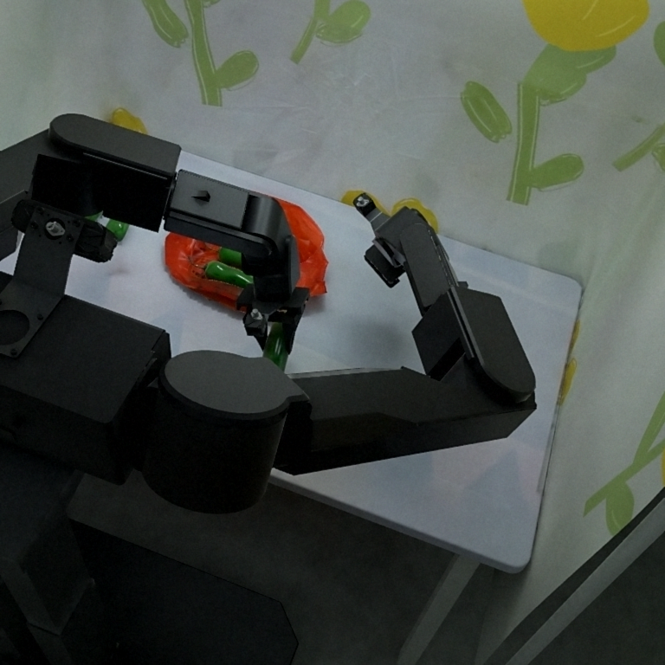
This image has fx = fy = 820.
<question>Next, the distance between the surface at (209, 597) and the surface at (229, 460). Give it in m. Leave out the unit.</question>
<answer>1.00</answer>
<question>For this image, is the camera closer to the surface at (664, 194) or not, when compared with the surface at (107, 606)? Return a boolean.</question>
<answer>true</answer>
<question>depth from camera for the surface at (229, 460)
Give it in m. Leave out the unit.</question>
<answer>0.71</answer>
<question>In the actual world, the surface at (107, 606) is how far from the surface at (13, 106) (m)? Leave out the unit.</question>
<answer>0.93</answer>
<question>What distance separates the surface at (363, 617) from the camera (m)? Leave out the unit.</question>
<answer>1.87</answer>
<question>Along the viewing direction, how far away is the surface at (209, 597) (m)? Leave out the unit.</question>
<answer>1.61</answer>
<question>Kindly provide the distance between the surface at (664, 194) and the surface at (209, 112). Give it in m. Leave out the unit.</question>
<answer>0.83</answer>
